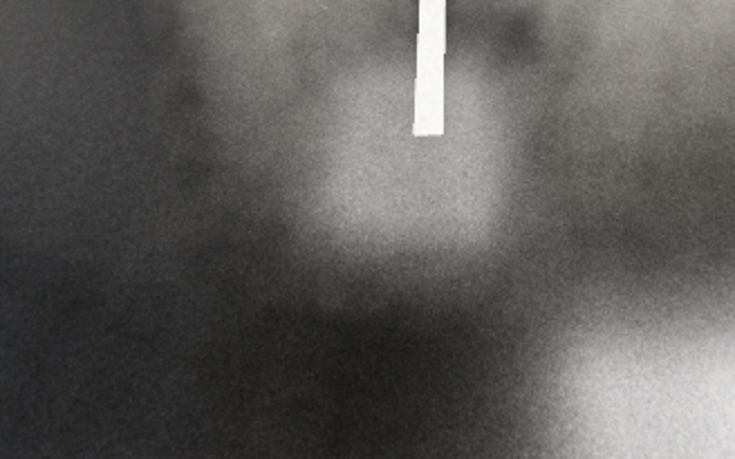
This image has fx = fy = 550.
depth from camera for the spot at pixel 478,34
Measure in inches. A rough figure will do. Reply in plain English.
The camera is separated from the spot at pixel 478,34 by 7 inches.

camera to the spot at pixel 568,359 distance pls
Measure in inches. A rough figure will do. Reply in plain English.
The distance from the camera to the spot at pixel 568,359 is 5 inches.

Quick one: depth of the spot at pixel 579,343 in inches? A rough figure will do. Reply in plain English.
Seen from the camera, the spot at pixel 579,343 lies at a depth of 5 inches.

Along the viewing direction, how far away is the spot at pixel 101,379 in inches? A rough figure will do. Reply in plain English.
From the lens, the spot at pixel 101,379 is about 6 inches away.

